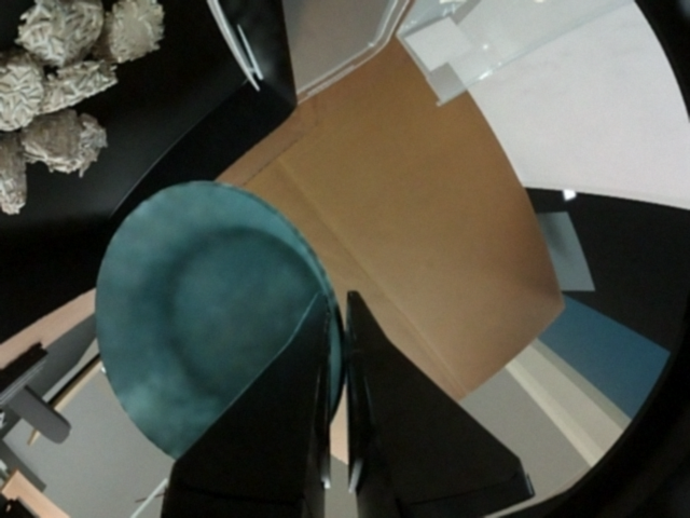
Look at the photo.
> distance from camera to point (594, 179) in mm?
354
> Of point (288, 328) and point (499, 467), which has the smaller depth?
point (499, 467)
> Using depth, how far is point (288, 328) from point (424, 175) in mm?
501
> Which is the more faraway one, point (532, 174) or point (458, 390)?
point (458, 390)
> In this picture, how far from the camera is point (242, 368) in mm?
139
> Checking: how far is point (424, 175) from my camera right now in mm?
559
